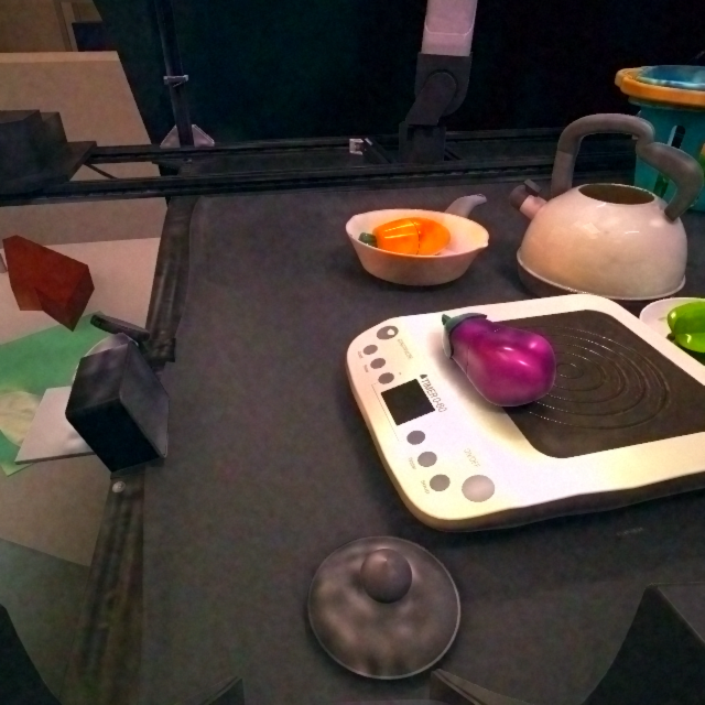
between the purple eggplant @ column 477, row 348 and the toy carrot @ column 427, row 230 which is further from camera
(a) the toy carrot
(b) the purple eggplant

a

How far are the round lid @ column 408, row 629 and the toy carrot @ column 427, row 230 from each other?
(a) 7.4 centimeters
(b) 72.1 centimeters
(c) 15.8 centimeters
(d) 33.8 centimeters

d

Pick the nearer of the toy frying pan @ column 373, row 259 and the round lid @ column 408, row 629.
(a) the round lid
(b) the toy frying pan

a

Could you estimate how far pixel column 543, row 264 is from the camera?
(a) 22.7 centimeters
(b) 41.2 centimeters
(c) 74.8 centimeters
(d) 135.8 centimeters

b

